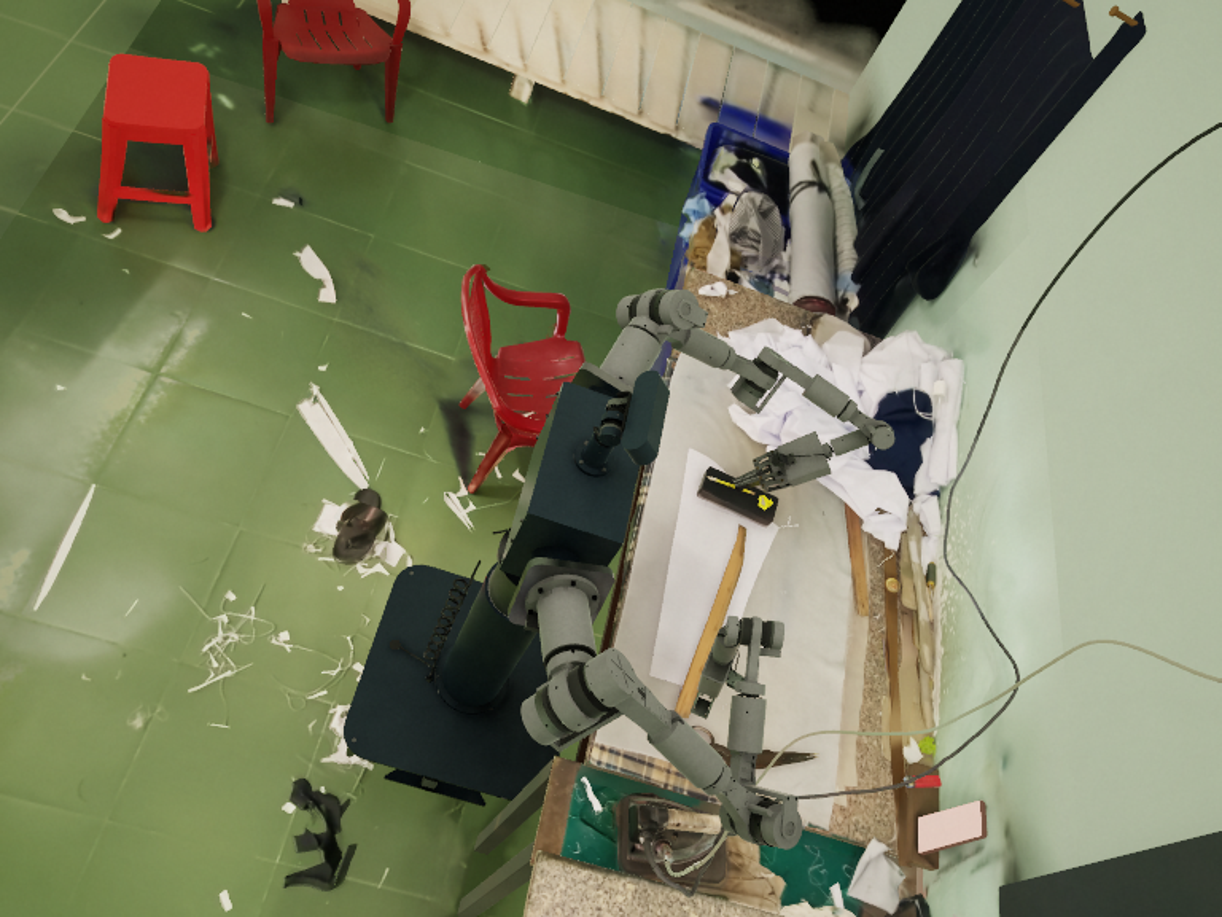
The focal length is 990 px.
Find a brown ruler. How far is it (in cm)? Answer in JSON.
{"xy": [890, 631], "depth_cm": 224.5}
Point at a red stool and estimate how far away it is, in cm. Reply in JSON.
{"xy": [188, 121], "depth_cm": 292.8}
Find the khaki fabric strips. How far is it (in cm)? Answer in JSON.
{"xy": [918, 593], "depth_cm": 228.9}
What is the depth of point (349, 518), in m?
2.89
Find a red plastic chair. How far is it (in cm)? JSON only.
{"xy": [495, 368], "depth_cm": 295.3}
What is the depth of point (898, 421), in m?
2.44
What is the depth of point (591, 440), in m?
1.58
